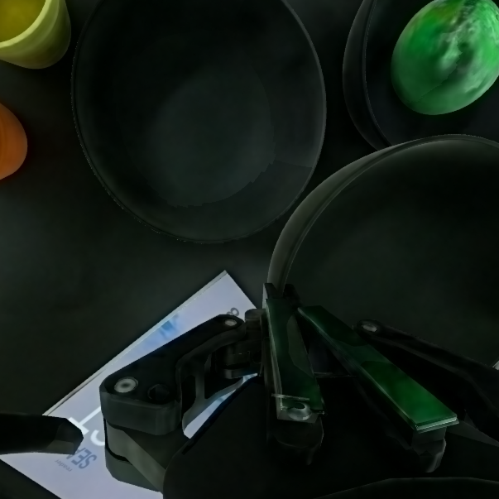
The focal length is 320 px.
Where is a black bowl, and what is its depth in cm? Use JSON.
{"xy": [241, 87], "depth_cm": 25.7}
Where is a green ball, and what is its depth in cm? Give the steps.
Position in the image: (453, 63)
Opposite edges: (412, 17), (486, 90)
Span in pixels = √((486 − 412)² + (90 − 17)²) = 104 px
Real span ≈ 7.6 cm
Distance from the camera = focal length × real span ÷ span in pixels = 320 × 7.6 ÷ 104 = 23.4 cm
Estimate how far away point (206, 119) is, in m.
0.262
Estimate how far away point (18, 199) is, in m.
0.257
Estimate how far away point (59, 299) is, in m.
0.285
